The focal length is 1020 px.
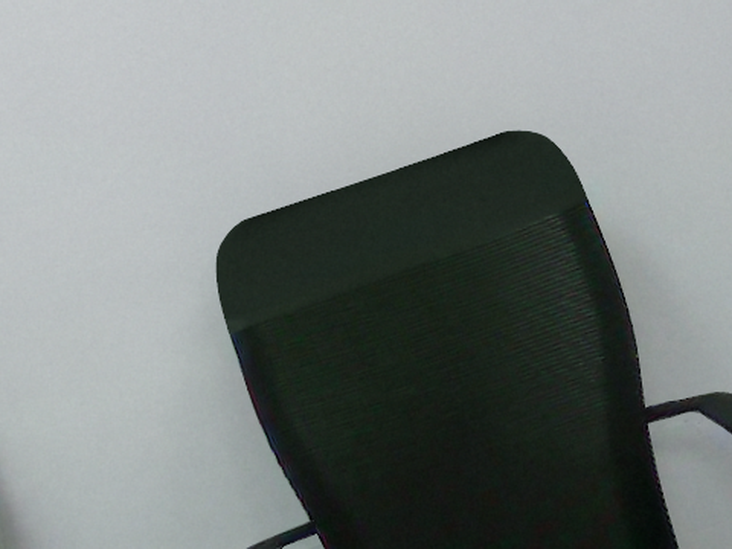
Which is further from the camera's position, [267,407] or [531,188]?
[531,188]

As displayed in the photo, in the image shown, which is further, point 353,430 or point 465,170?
point 465,170

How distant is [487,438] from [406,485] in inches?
4.35

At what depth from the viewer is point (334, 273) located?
1253 millimetres

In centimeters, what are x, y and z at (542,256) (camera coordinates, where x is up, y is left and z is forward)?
(2.1, -21.5, 125.8)

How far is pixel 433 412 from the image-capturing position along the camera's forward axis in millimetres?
1210

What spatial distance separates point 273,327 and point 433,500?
0.279 meters

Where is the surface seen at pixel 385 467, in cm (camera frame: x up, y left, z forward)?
(-22.4, -2.2, 119.3)

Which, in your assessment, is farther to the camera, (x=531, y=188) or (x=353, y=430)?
(x=531, y=188)

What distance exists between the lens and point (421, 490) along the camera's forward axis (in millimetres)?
1201

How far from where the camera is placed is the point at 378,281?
4.112 feet

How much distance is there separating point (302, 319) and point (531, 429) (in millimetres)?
301

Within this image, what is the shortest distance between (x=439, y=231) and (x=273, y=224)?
20.6cm

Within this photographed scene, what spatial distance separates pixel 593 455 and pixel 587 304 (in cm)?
18.0

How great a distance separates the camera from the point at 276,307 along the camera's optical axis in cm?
123.3

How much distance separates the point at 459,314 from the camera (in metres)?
1.241

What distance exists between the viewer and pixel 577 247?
1257mm

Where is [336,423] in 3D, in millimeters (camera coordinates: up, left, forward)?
(-173, 35, 1193)

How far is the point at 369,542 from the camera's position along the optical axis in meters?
1.194

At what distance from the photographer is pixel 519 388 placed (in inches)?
48.08

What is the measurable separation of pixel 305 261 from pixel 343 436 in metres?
0.220
